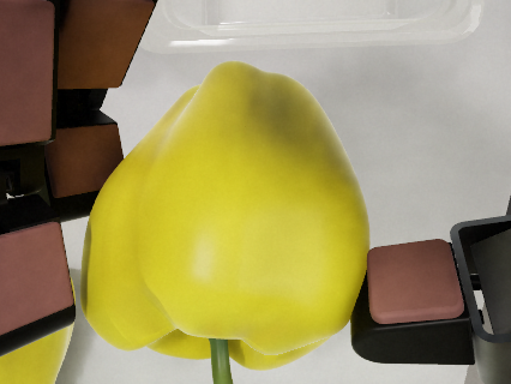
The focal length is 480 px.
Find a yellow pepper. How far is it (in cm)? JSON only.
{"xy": [169, 238], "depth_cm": 10.3}
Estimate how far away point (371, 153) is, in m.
0.281
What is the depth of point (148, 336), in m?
0.117
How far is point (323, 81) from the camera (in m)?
0.285
